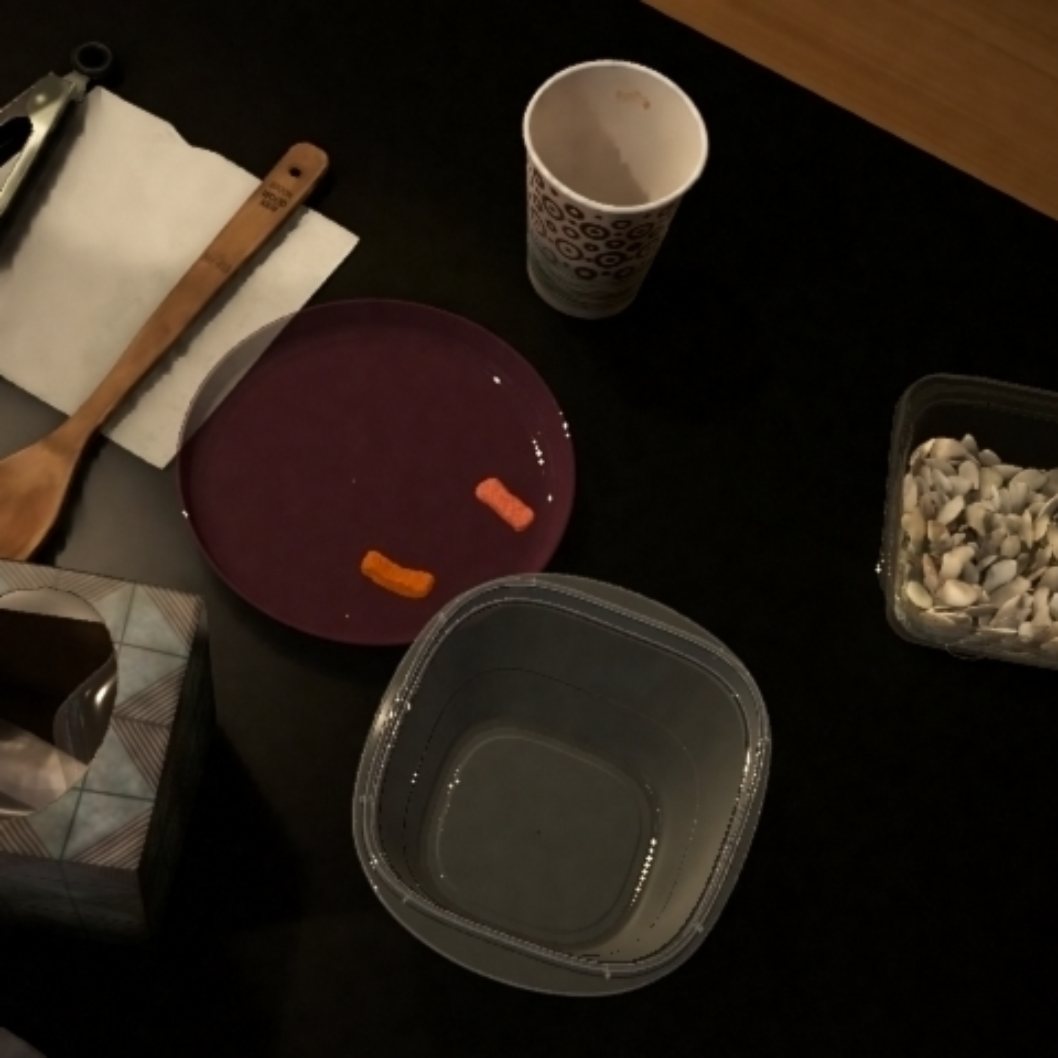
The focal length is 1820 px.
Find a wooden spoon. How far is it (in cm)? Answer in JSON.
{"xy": [54, 459], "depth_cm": 83.8}
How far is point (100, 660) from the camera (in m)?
0.77
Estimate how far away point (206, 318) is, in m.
0.90
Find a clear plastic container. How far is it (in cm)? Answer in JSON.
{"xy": [1041, 419], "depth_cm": 90.2}
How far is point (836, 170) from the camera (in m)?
1.02
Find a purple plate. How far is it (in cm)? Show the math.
Pixel: (325, 444)
Opposite edges: (204, 558), (537, 374)
Size in the image = √((537 − 204)² + (558 − 374)²) = 380 px
True size ≈ 18.4 cm
Distance from the camera = focal length × true size / size in the image = 1820 × 18.4 / 380 = 88.1 cm
